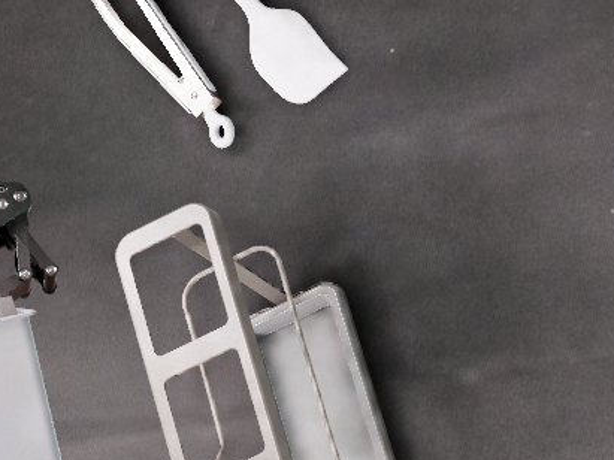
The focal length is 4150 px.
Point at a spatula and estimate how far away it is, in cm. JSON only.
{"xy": [284, 66], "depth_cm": 236.6}
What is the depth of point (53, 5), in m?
2.46
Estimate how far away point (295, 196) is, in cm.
234.6
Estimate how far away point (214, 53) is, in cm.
239.6
